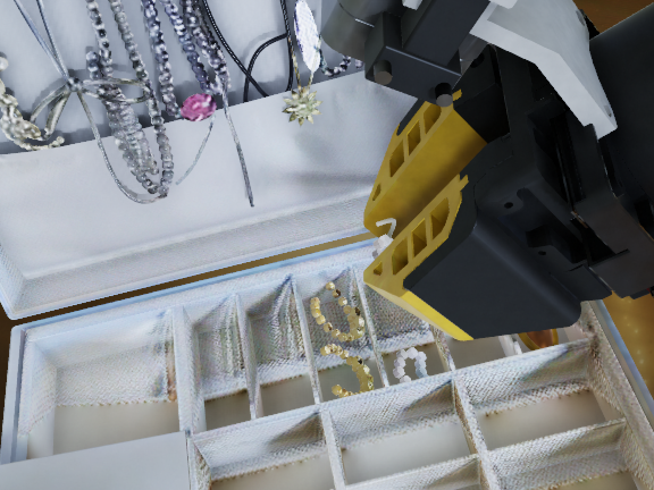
Could you figure out which of the silver ribbon necklace located at (61, 101) and the spot at pixel (561, 110) is farther away? Answer: silver ribbon necklace located at (61, 101)
Looking at this photo, what's the depth of the white beaded earring located at (403, 355) (centimeters)? A rough figure will do. Number only. Answer: 30
What distance separates the black cord necklace located at (248, 78) from the camera (centimeters)? A rough figure will do. Number only. Answer: 31
distance from camera to the spot at pixel (167, 176) (centimeters)? A rough figure will do. Number only. Answer: 32
What distance is the spot at pixel (81, 134) from the camera at (centimeters)? A rough figure will do. Number only. Answer: 32
